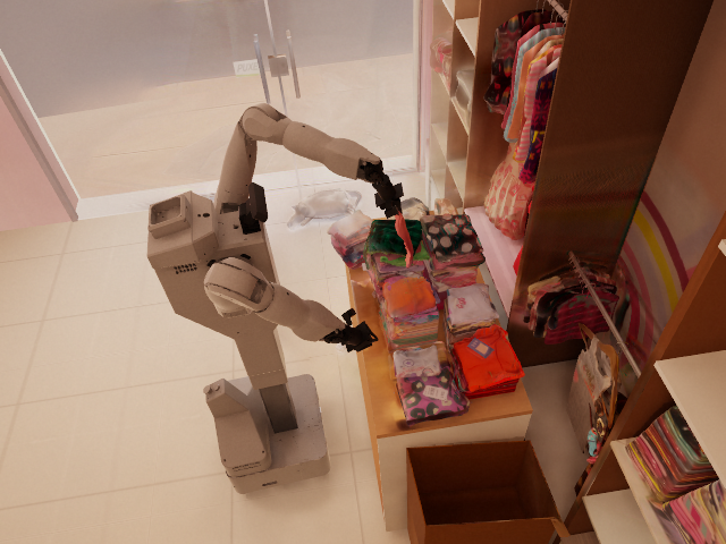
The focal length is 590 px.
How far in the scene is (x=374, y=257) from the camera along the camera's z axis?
7.423ft

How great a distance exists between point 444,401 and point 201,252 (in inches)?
39.63

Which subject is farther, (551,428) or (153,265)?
(551,428)

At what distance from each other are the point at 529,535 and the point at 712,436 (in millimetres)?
1012

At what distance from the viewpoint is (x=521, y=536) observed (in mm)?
2136

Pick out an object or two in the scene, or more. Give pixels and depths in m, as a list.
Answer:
- coral red shirt (402, 230): 2.048 m
- orange shirt (420, 295): 2.203 m
- pale lilac shirt (466, 312): 2.233 m
- wooden clothes hanger (601, 362): 2.256 m

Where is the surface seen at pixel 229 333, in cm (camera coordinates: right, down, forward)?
(-51.8, 24.0, 227.6)

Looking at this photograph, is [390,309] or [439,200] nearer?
[390,309]

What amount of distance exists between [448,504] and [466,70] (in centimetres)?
211.4

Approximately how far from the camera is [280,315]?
1636 mm

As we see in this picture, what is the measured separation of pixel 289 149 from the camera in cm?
195.1

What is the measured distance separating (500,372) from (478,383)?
0.092 metres

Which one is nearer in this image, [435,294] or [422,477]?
[435,294]

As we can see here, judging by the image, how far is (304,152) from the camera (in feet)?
6.324

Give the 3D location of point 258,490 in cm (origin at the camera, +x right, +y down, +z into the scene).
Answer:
(-52.7, 109.6, 293.8)

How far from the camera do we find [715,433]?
52.50 inches

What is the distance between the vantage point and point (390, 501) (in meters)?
2.569

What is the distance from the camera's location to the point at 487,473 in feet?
7.870
